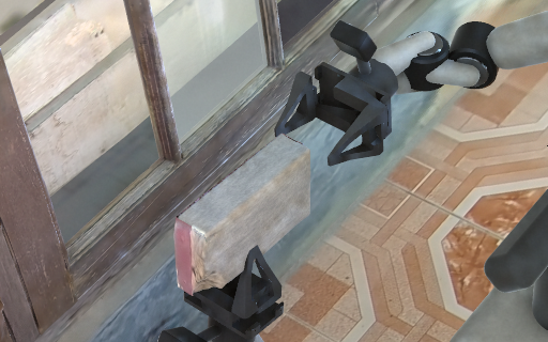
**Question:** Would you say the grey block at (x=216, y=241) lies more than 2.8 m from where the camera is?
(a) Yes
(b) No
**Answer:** (b) No

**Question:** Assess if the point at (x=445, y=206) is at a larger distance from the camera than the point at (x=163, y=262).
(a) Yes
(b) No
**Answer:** (a) Yes

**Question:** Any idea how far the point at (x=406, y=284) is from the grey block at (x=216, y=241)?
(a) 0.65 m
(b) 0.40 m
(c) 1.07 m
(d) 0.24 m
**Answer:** (a) 0.65 m

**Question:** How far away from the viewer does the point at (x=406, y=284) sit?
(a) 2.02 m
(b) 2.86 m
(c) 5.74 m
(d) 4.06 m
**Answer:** (a) 2.02 m

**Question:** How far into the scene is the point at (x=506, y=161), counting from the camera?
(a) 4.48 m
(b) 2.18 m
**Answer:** (b) 2.18 m

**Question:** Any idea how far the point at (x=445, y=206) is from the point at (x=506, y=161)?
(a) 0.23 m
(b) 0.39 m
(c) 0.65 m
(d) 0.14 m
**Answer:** (d) 0.14 m

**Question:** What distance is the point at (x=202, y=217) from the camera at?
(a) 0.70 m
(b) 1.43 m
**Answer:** (b) 1.43 m

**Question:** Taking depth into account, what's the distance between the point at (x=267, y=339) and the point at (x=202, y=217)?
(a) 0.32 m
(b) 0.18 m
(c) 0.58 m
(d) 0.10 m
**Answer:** (c) 0.58 m

